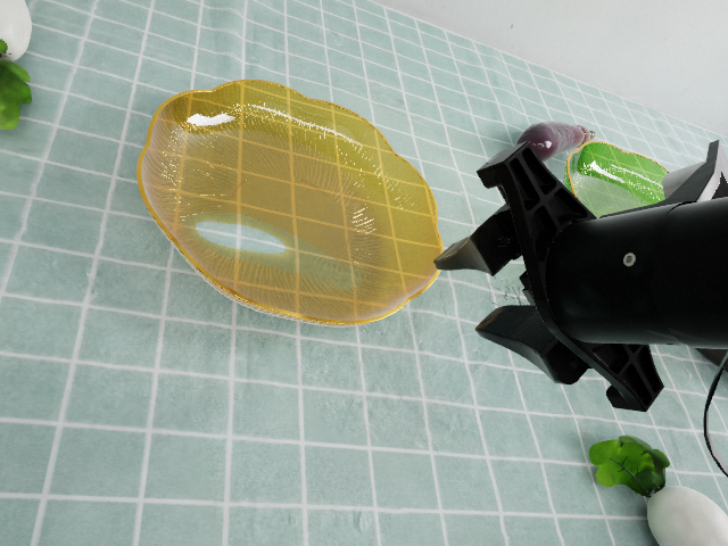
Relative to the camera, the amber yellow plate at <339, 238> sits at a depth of 497 millimeters.
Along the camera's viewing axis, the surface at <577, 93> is 900 millimeters out.
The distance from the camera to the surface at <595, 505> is 448 millimeters.
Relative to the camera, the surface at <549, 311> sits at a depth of 269 millimeters.
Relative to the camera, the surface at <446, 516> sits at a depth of 390 millimeters.
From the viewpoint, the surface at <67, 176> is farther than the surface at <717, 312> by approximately 216 millimeters.
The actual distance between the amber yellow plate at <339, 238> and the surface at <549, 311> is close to 255 millimeters.
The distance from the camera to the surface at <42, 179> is 412 millimeters.
